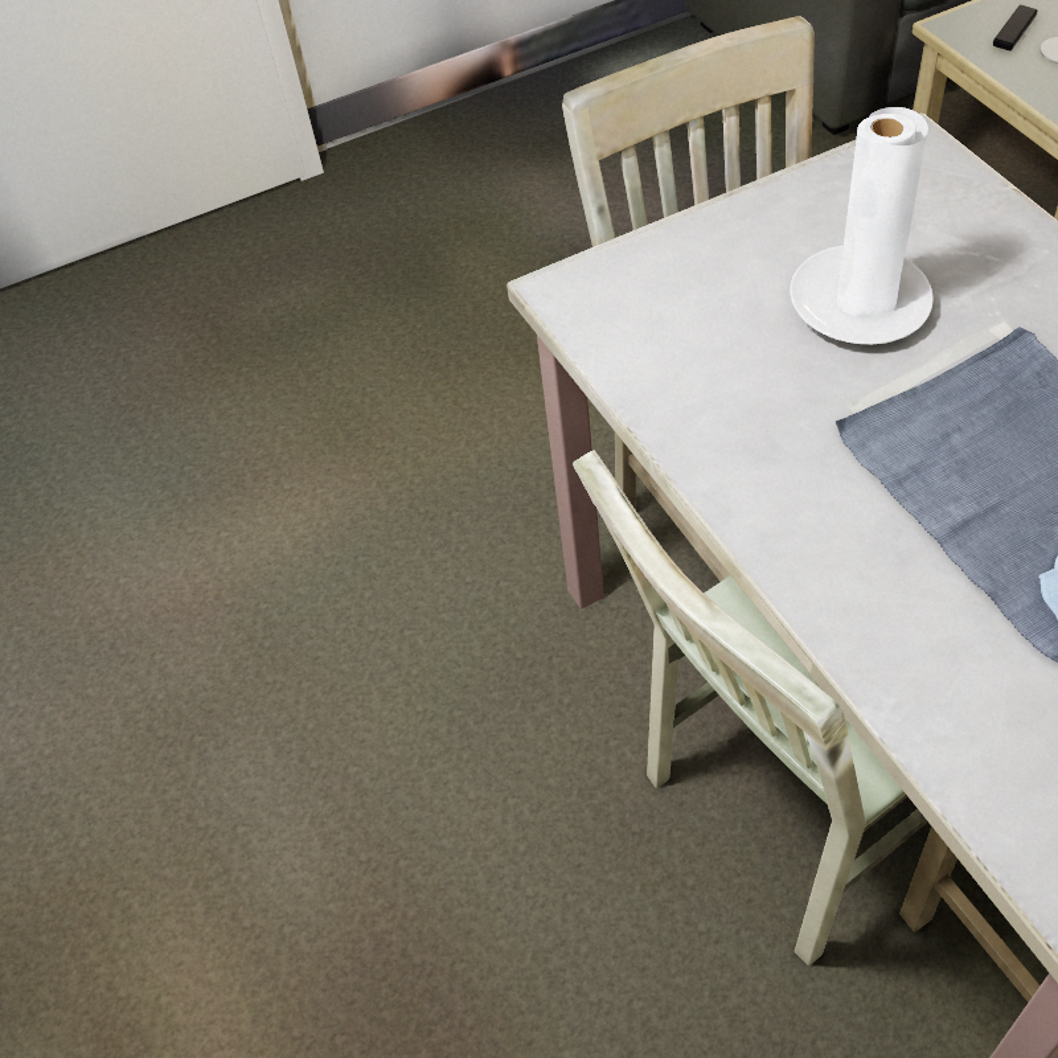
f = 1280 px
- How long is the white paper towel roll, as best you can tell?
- 0.28 metres
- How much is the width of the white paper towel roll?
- 0.08 metres
